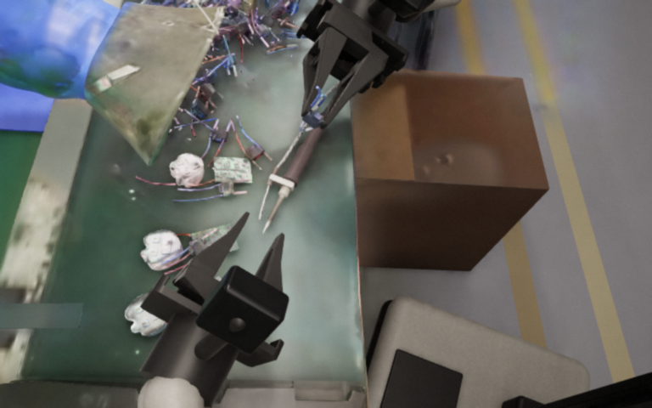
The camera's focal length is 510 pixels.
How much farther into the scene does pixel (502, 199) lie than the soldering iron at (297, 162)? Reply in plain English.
About 44.6cm further away.

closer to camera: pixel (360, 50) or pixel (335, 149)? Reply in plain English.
Pixel (360, 50), it seems.

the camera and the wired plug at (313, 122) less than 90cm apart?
yes

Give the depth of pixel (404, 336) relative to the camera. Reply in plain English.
That's 112.4cm.

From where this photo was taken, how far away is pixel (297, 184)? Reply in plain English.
Roughly 62.7cm from the viewpoint.

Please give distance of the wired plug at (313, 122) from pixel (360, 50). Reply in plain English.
They're about 8.1cm apart.

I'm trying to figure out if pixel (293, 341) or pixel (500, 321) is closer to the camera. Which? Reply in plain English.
Pixel (293, 341) is in front.

